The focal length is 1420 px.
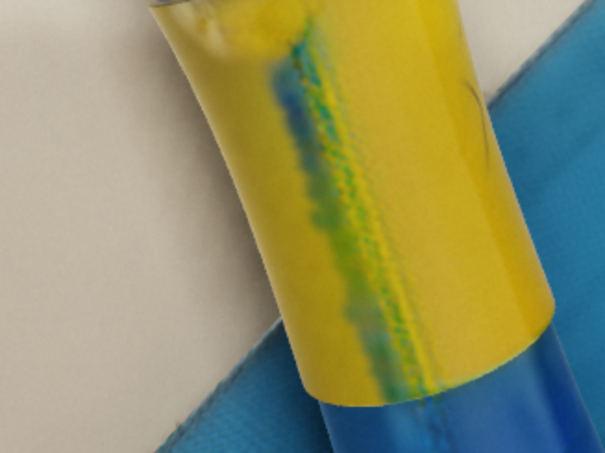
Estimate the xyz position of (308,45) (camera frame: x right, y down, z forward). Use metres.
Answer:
(0.001, -0.021, 0.166)

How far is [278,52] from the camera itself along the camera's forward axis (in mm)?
167

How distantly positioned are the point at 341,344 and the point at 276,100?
0.033 m

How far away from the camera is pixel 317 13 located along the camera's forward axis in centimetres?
16.5

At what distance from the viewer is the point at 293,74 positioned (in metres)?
0.168

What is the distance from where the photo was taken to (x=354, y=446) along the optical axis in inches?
7.46

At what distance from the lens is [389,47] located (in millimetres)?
168

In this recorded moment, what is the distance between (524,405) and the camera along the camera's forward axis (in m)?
0.184

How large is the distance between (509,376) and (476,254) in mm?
17

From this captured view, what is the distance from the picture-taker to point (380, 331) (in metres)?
0.178

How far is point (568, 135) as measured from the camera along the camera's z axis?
0.221 metres

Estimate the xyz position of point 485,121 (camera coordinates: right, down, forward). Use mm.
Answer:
(24, -14, 182)

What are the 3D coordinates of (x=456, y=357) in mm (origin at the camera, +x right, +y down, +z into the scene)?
(19, 16, 178)

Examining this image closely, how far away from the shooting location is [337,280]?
0.582 feet
